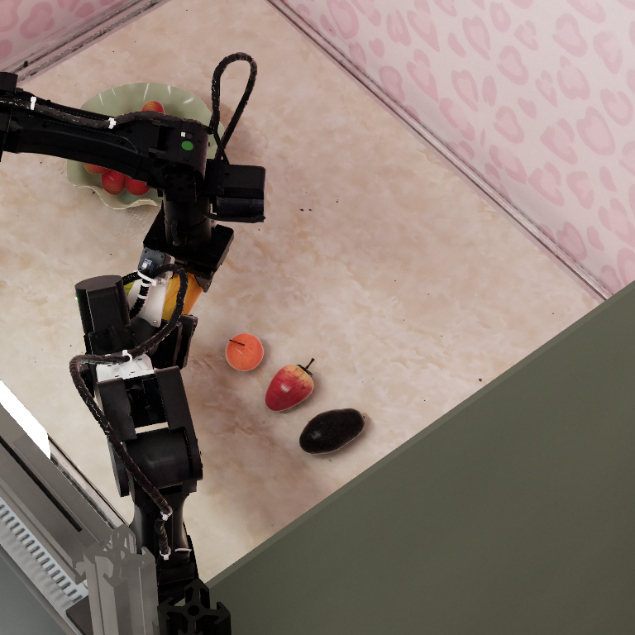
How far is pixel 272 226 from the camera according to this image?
3018 millimetres

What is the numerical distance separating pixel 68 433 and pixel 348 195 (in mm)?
542

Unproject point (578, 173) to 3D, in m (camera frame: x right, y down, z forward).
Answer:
(0.348, -0.192, 2.892)

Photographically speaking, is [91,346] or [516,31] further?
[516,31]

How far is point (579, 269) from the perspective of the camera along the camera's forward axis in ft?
9.847

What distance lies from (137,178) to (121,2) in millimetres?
779

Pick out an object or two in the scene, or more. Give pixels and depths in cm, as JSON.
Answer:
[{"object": "dark avocado", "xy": [318, 435], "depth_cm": 276.7}, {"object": "red yellow strawberry", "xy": [277, 397], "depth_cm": 281.7}, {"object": "orange fruit", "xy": [236, 353], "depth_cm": 284.7}]

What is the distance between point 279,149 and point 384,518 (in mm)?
1387

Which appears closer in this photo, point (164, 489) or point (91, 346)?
point (164, 489)

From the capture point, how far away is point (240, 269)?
9.755 feet

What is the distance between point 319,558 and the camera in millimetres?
1744

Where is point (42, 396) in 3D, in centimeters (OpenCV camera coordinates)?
(-36.1, 10.4, 285.0)

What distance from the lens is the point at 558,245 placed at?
3.028 m

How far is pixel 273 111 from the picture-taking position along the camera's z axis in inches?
123.71

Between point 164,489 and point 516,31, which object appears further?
point 516,31

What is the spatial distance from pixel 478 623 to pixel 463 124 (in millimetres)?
1116

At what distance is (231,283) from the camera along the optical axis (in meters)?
2.960

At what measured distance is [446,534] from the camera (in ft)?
6.218
